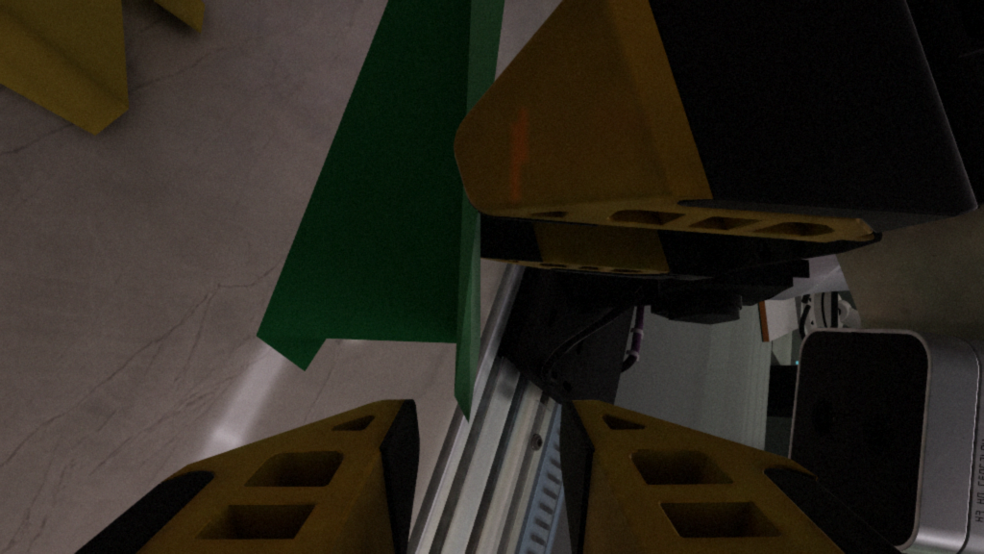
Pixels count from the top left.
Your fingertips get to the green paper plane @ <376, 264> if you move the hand 3.0 centimeters to the left, 0.5 centimeters up and 5.1 centimeters forward.
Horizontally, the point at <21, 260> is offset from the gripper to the left.
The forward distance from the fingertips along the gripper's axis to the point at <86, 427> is 7.2 centimeters.
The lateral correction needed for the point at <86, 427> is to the left.
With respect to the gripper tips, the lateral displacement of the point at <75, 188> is 15.6 centimeters to the left.
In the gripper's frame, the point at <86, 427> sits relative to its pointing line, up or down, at 7.5 centimeters down.
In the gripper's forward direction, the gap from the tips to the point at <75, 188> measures 12.1 centimeters.
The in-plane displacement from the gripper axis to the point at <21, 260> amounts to 16.5 centimeters to the left and 1.8 centimeters down.
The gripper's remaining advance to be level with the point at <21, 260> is 9.5 centimeters.
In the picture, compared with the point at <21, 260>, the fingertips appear lower.
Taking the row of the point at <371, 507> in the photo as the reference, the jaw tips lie above it.
